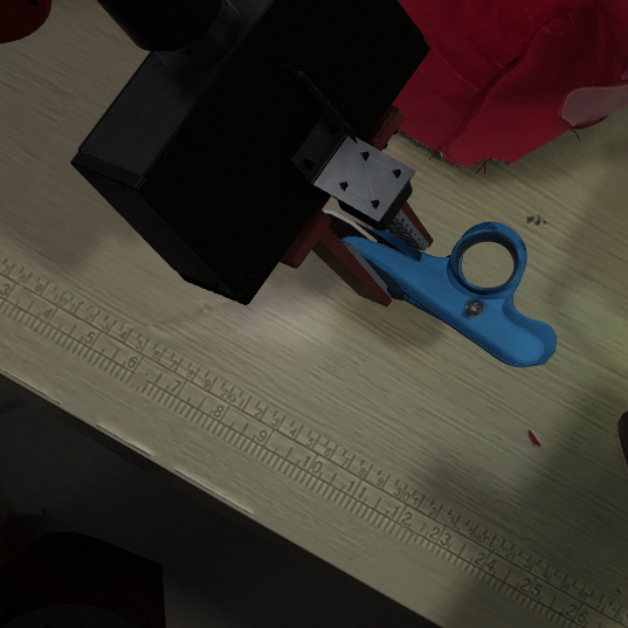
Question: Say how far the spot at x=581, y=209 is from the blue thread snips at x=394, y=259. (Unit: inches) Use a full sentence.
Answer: The Euclidean distance from the spot at x=581, y=209 to the blue thread snips at x=394, y=259 measures 6.7 inches.

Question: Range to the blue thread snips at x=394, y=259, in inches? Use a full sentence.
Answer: From the lens, the blue thread snips at x=394, y=259 are about 42.0 inches away.

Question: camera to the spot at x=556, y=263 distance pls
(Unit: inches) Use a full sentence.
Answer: The camera's distance to the spot at x=556, y=263 comes out to 47.0 inches.

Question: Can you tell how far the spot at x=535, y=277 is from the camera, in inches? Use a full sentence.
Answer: The distance from the camera to the spot at x=535, y=277 is 46.9 inches.

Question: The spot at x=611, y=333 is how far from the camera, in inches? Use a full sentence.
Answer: The scene depth at the spot at x=611, y=333 is 46.5 inches.

